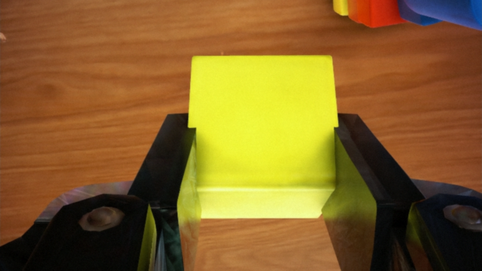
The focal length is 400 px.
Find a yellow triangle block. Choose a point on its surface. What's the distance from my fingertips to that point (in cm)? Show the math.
Where the fingertips would meet: pixel (260, 154), depth ≈ 9.0 cm
Yellow triangle block: pixel (243, 119), depth ≈ 7.7 cm
Ahead = object depth - fingertip depth = 7.7 - 9.0 = -1.3 cm
Right of the fingertips ≈ -0.4 cm
Down from the fingertips ≈ -0.7 cm
Distance = √(ahead² + right² + down²) = √((-1.3)² + (-0.4)² + (-0.7)²) = 1.5 cm
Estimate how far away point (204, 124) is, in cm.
7.6
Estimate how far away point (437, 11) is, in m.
0.144
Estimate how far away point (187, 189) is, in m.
0.062
